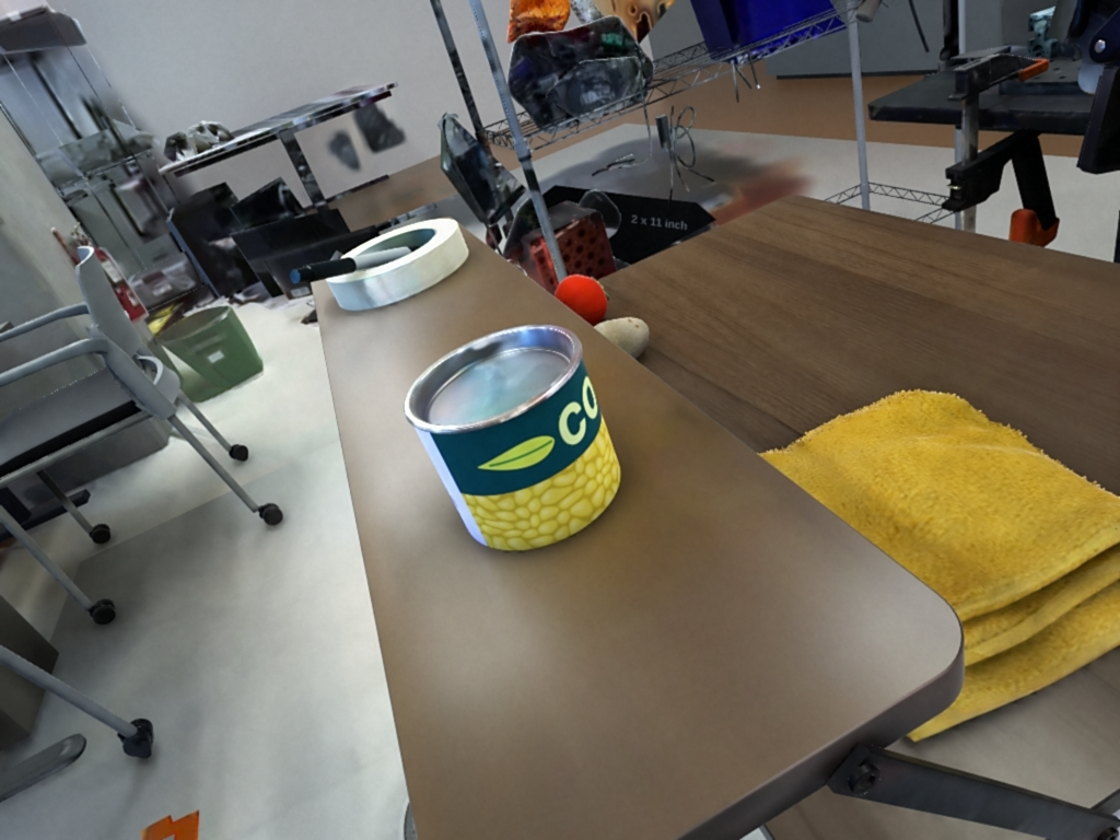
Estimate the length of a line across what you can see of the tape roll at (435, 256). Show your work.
True size ≈ 10.9 cm
Opposite edges: (332, 293), (462, 237)
Size in the image = sqrt((462 - 332)^2 + (293 - 237)^2) = 142 px
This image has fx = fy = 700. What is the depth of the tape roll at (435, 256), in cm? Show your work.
Distance = focal length * true size / size in the image = 700 * 10.9 / 142 = 53.7 cm
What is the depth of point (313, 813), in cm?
115.6
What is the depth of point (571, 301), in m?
0.659
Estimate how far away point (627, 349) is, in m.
0.591
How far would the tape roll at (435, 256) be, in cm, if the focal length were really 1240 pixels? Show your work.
Distance = focal length * true size / size in the image = 1240 * 10.9 / 142 = 95.2 cm
